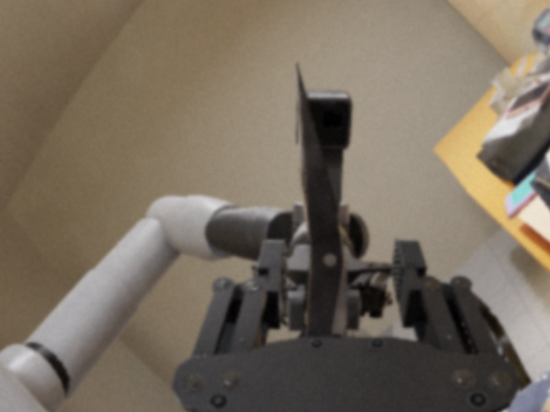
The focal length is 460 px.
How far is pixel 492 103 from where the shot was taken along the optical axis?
118.8 cm

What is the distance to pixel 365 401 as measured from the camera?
0.105 m

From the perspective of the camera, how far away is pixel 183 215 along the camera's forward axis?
0.630 meters

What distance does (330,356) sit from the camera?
0.119 metres

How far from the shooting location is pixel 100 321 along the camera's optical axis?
1.843 feet

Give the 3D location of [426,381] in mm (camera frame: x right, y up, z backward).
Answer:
(38, -46, -109)

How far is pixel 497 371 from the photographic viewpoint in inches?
4.25

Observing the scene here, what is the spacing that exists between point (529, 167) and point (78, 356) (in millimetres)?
744

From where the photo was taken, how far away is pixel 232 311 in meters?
0.153

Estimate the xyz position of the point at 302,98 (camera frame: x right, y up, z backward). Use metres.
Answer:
(0.012, 0.049, -0.206)

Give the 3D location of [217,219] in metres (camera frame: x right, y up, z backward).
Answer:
(-0.072, -0.017, -0.585)

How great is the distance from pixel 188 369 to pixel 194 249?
20.31 inches

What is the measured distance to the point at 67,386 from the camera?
0.506 m

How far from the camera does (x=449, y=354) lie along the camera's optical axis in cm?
11.5
